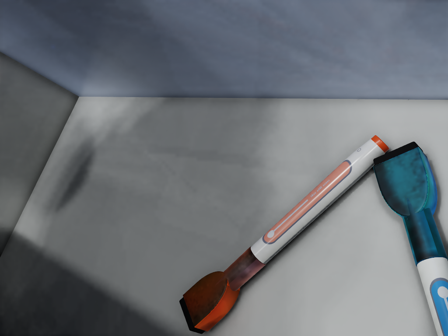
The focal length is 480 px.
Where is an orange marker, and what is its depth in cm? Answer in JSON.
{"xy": [246, 266], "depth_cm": 21.3}
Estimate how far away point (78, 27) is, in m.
0.27
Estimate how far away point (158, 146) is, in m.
0.32
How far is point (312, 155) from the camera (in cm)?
22.9
